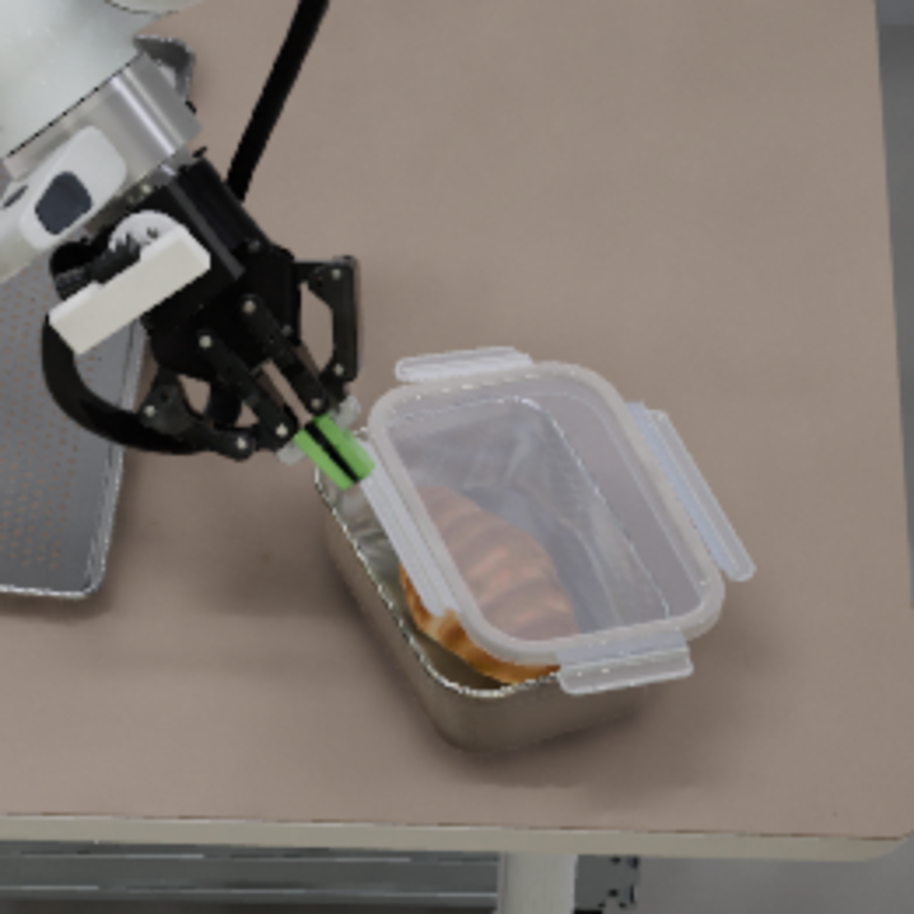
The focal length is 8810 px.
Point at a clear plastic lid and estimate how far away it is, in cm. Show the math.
Location: (478, 488)
Endpoints: (371, 413), (717, 616)
Size in pixels = √((717 − 371)² + (616 − 413)²) = 401 px
True size ≈ 20.5 cm
Depth = focal length × true size / size in pixels = 8810 × 20.5 / 401 = 450.4 cm
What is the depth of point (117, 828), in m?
4.26
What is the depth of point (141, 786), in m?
4.27
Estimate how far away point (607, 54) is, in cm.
464.3
